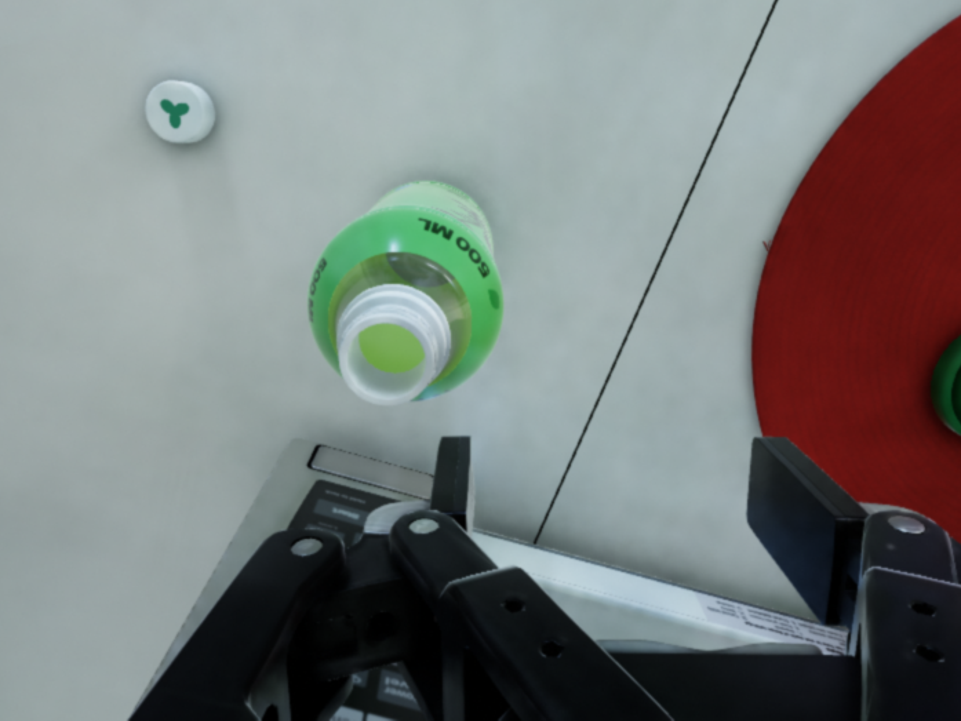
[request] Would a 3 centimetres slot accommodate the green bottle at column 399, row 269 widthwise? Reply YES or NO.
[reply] NO.
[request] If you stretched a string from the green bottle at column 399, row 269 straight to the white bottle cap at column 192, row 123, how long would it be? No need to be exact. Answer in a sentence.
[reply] Measured point to point, the green bottle at column 399, row 269 and the white bottle cap at column 192, row 123 are 20 centimetres apart.
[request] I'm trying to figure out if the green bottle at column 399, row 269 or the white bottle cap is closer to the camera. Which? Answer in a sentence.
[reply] Of the green bottle at column 399, row 269 and the white bottle cap, the lower depth value goes to the green bottle.
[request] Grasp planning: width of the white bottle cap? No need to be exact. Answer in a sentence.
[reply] The width across the white bottle cap works out to 3 centimetres.
